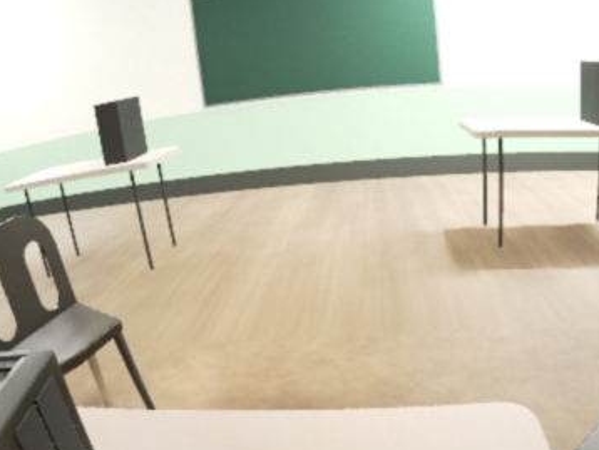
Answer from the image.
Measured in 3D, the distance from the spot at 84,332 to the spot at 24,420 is 1.28 meters.
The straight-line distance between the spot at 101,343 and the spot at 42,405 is 1.19 meters.
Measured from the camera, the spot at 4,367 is 0.41 meters away.
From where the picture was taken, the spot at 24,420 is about 0.35 meters away.
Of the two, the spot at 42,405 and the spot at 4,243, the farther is the spot at 4,243.
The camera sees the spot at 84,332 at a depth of 1.53 meters.
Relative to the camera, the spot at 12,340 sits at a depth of 1.47 meters.
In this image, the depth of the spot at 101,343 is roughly 1.49 meters.
